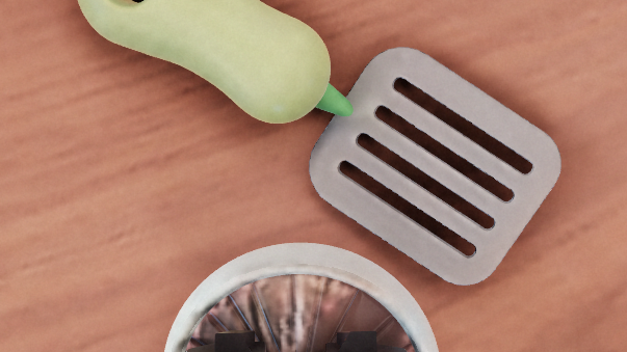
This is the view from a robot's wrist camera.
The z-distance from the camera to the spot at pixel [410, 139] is 0.208 metres.
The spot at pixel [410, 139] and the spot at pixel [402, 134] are 0.004 metres apart.
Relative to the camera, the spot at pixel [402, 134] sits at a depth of 0.212 metres.
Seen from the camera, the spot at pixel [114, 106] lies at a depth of 0.211 metres.
